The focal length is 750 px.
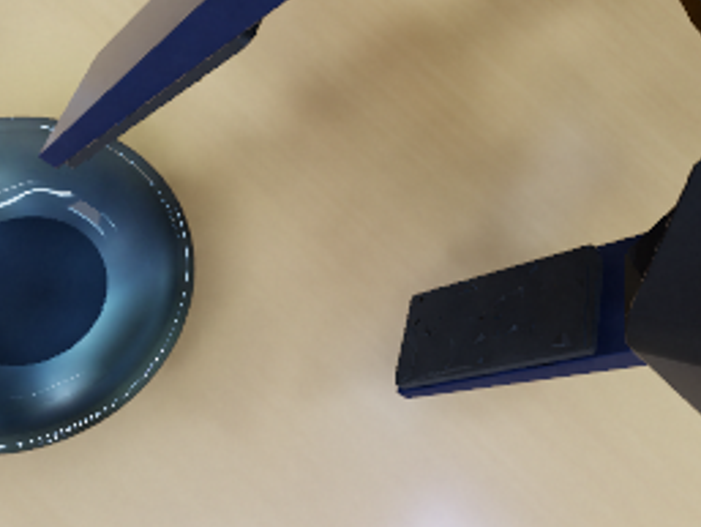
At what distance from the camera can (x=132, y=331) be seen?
20.9cm

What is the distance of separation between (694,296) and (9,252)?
0.192 m

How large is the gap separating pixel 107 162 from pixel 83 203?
0.017m

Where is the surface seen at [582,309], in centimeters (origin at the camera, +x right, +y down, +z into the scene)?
(4.6, 0.9, 15.2)

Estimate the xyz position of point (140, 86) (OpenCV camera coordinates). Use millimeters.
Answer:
(-31, -26, 108)

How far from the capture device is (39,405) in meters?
0.197

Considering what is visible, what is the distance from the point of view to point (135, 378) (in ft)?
0.631

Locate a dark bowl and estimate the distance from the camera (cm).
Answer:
(4, 266), 21.2 cm

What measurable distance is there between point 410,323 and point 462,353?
21 mm

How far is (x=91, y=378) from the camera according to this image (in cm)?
20.3

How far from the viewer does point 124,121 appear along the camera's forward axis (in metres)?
0.116

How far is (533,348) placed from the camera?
15.5 cm

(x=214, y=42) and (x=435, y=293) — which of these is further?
(x=435, y=293)

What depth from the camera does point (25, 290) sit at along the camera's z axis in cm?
21.1

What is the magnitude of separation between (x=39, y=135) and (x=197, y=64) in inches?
4.97

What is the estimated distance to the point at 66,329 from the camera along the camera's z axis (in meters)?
0.210
